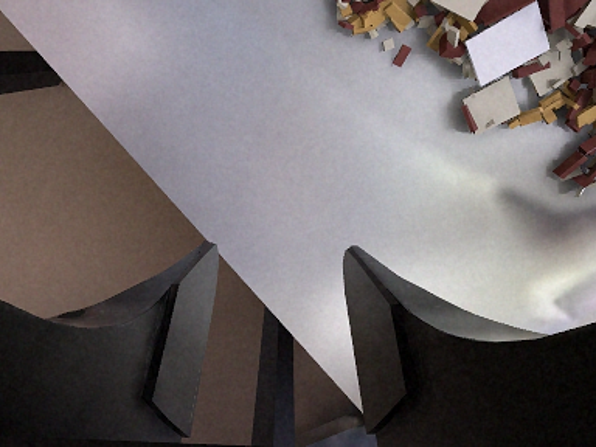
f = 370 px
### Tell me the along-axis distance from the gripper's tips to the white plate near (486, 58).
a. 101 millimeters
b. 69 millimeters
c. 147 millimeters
a

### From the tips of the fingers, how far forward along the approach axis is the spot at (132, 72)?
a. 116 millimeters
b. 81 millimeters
a

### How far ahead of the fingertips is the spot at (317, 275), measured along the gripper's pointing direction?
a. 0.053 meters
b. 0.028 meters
a

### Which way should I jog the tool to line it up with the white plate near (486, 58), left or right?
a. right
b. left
a

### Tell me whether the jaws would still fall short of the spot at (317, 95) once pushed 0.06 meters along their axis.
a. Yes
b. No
a

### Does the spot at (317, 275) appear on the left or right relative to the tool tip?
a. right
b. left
a

